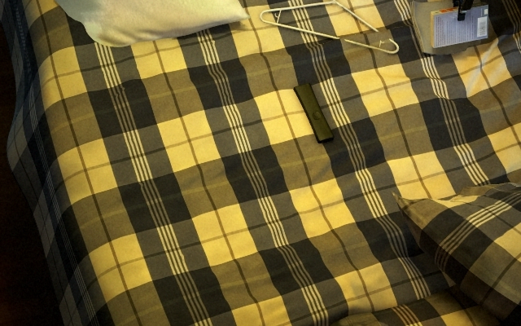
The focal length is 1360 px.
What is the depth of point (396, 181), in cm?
381.7
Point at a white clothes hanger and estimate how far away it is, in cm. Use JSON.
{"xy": [320, 3], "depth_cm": 404.4}
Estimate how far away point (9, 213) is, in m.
4.31
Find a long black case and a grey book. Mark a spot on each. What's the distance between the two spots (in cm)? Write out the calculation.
Long black case: pixel (307, 96), depth ≈ 389.1 cm
Grey book: pixel (444, 34), depth ≈ 392.5 cm
Gap across the image ≈ 43.5 cm
Depth gap = 392.5 − 389.1 = 3.4 cm
Total distance = √(gap across the image² + depth gap²) = √(43.5² + 3.4²) = 43.6 cm
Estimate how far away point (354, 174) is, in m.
3.81
